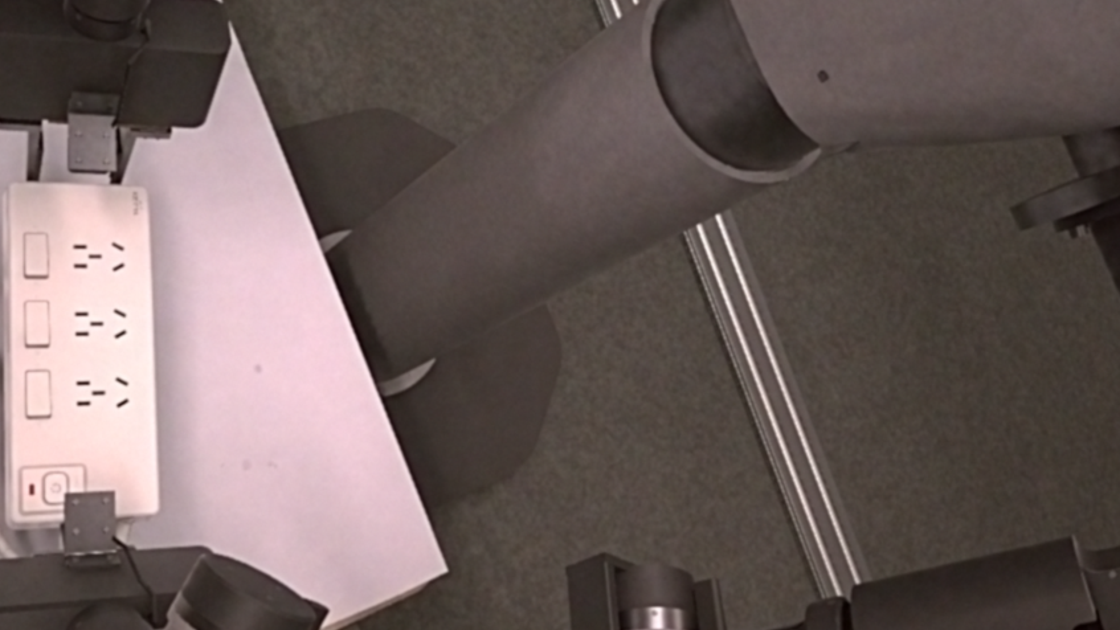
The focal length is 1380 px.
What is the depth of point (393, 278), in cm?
142.2
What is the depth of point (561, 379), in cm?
188.4
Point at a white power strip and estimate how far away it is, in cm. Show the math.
Position in the image: (81, 428)
Opposite edges: (4, 364), (154, 362)
Apparent size = √((154 − 4)² + (364 − 362)²) = 150 px
Physical size ≈ 9.0 cm
Distance = focal length × physical size ÷ apparent size = 1380 × 9.0 ÷ 150 = 82.8 cm
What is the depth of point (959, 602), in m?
0.748
